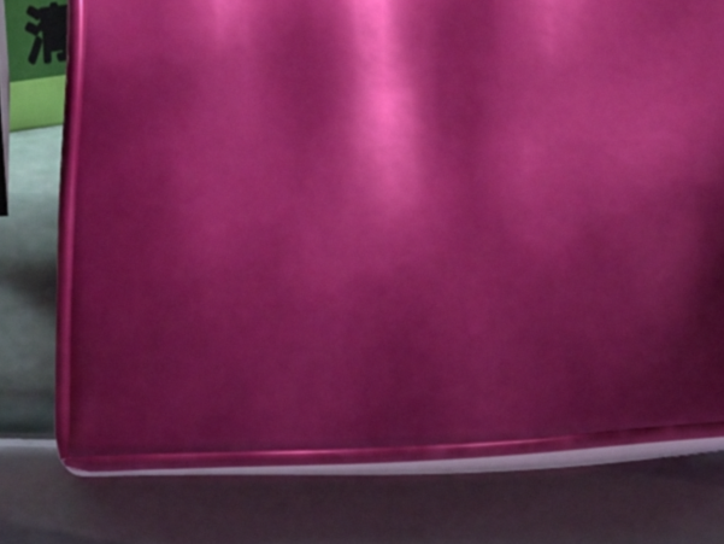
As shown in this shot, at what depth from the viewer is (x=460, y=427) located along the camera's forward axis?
0.422m

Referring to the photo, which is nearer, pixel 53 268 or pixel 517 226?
pixel 517 226

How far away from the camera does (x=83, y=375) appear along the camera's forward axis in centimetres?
42.2

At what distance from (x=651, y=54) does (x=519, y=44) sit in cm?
1.5

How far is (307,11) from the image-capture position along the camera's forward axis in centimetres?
43.7

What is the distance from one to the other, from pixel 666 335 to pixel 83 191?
2.71 inches

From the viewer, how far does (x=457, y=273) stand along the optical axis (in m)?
0.426

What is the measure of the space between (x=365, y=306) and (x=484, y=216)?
17 millimetres

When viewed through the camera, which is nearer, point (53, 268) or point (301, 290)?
point (301, 290)

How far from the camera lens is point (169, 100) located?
1.417 ft

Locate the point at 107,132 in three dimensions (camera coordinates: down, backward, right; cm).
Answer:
(-1.6, -43.1, -2.9)

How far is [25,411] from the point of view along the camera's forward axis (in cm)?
47.3

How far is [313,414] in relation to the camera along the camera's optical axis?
1.384 ft

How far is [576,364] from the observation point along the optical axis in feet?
1.395

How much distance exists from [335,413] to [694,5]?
65mm

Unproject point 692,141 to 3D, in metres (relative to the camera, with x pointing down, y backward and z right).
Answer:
(-0.015, -0.433, 0.038)

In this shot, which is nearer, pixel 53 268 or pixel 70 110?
pixel 70 110
